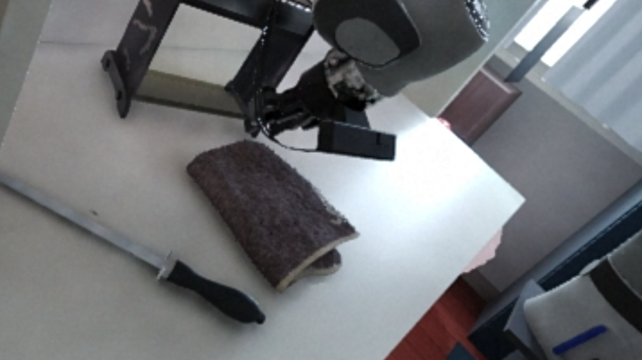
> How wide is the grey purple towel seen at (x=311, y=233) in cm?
approximately 19.6 cm
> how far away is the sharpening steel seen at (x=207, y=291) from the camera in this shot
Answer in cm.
approximately 46.3 cm
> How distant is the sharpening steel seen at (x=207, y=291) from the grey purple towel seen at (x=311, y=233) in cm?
approximately 15.4 cm
